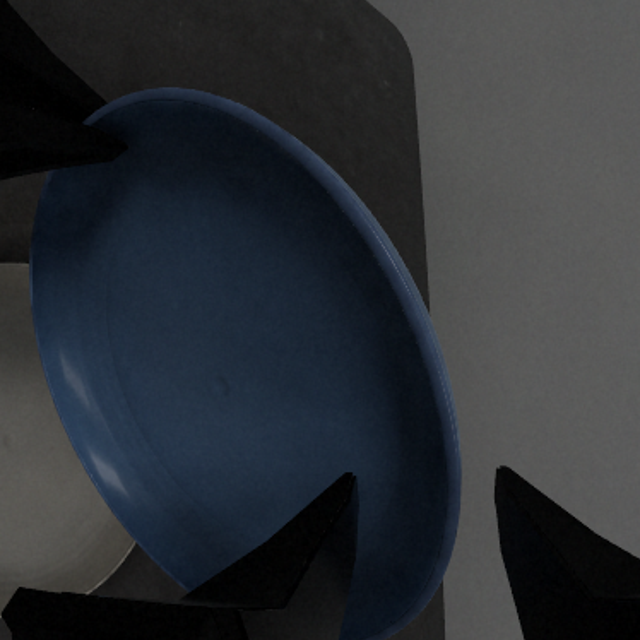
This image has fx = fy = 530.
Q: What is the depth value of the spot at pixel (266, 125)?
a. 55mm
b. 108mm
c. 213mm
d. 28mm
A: b
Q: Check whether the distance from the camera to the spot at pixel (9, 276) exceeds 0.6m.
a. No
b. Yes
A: a
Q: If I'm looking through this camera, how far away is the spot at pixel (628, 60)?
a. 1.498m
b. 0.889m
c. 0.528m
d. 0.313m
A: c
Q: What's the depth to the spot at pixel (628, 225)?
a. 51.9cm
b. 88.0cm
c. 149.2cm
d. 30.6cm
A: a
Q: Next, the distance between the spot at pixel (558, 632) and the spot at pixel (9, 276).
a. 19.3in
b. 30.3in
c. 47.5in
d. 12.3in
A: d
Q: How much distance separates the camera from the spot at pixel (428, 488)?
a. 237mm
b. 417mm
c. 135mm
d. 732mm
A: c
